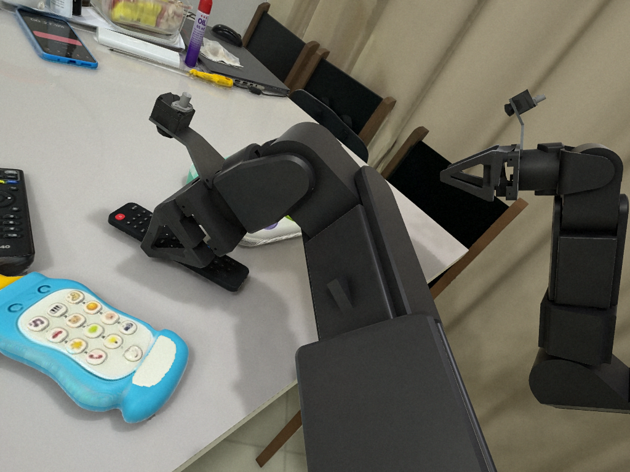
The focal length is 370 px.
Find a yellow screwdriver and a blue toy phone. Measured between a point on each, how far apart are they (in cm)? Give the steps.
Yellow screwdriver: pixel (220, 82), depth ~ 82.1 cm
Blue toy phone: pixel (147, 363), depth ~ 26.7 cm
Gap across the image ~ 44.7 cm
Depth gap = 82.1 - 26.7 = 55.4 cm
Total distance = sqrt(gap across the image**2 + depth gap**2) = sqrt(44.7**2 + 55.4**2) = 71.2 cm
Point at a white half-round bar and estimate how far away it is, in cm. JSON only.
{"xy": [118, 41], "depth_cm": 73.1}
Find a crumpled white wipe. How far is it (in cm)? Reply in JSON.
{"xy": [213, 46], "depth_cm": 93.1}
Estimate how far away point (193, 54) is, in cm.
83.3
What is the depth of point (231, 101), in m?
0.803
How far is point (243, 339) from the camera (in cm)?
35.8
